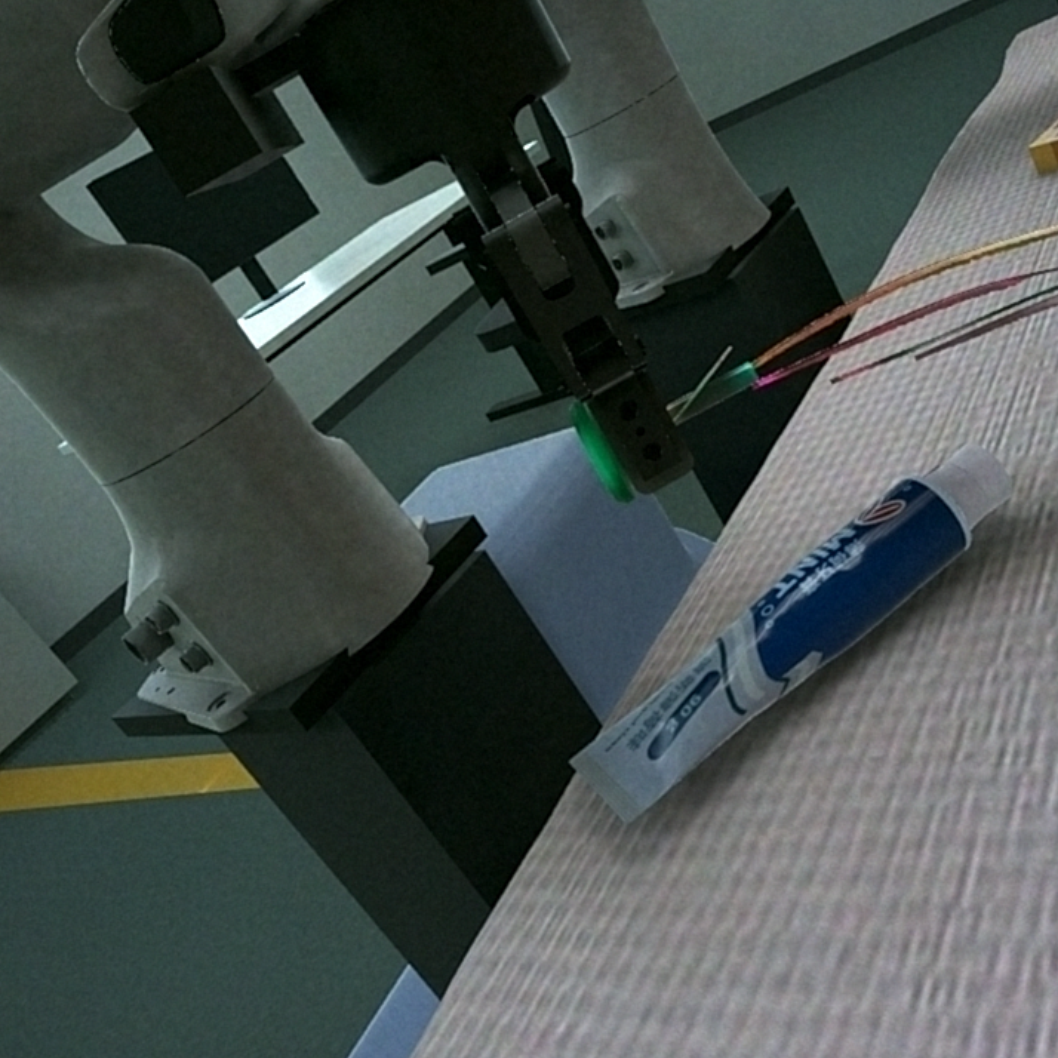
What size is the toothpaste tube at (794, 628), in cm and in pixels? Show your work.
True size ≈ 19.0 cm
Edge pixels: (597, 791), (998, 461)
Size in pixels = √((998 − 597)² + (791 − 461)²) = 519 px
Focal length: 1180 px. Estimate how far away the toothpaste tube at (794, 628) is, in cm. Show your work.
Distance from the camera = focal length × true size / size in pixels = 1180 × 19.0 / 519 = 43.2 cm
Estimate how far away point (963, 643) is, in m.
0.402
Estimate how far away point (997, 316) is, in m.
0.621
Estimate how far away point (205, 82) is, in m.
0.314
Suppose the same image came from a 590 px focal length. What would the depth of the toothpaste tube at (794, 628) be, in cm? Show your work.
Distance from the camera = focal length × true size / size in pixels = 590 × 19.0 / 519 = 21.6 cm
